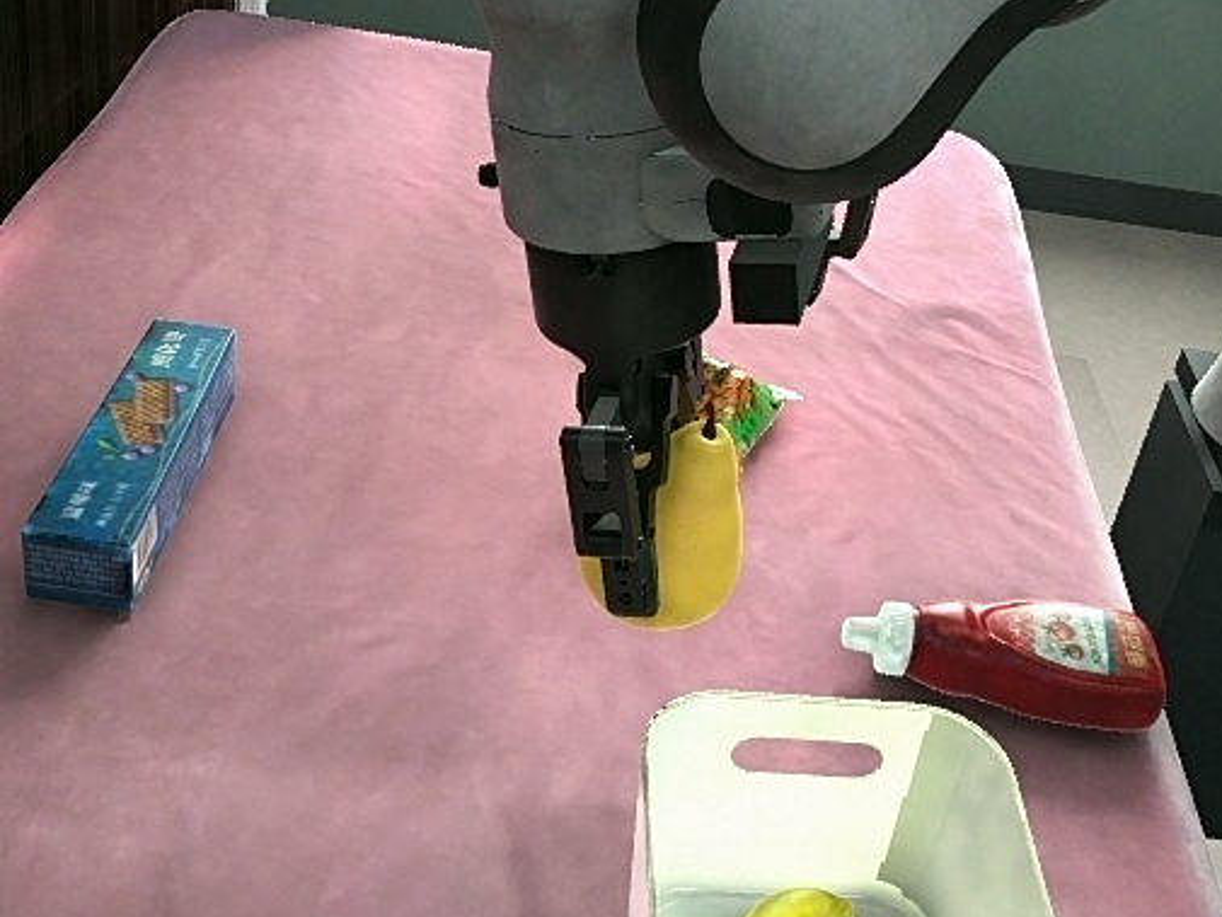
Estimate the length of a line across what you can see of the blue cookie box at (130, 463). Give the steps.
Physical size ≈ 6.6 cm
Edges: (80, 439), (188, 491)
Size in the image = √((188 − 80)² + (491 − 439)²) = 120 px
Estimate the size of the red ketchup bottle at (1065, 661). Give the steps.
Physical size ≈ 13.7 cm
Edges: (912, 640), (1163, 676)
Size in the image = √((1163 − 912)² + (676 − 640)²) = 254 px
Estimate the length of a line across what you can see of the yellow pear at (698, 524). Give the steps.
Physical size ≈ 9.0 cm
Edges: (668, 628), (726, 430)
Size in the image = √((726 − 668)² + (628 − 430)²) = 206 px
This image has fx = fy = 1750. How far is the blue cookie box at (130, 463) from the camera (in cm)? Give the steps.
Distance from the camera = focal length × physical size ÷ size in the image = 1750 × 6.6 ÷ 120 = 96.2 cm
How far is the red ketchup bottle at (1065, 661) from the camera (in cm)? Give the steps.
Distance from the camera = focal length × physical size ÷ size in the image = 1750 × 13.7 ÷ 254 = 94.4 cm
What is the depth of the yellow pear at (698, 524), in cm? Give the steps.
Distance from the camera = focal length × physical size ÷ size in the image = 1750 × 9.0 ÷ 206 = 76.5 cm
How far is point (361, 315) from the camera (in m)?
1.162
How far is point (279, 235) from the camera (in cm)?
122.8
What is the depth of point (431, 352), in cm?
114.2
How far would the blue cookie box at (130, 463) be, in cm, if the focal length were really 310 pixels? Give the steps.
Distance from the camera = focal length × physical size ÷ size in the image = 310 × 6.6 ÷ 120 = 17.1 cm
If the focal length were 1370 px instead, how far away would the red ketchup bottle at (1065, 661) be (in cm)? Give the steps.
Distance from the camera = focal length × physical size ÷ size in the image = 1370 × 13.7 ÷ 254 = 73.9 cm
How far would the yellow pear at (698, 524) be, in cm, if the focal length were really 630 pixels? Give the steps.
Distance from the camera = focal length × physical size ÷ size in the image = 630 × 9.0 ÷ 206 = 27.5 cm
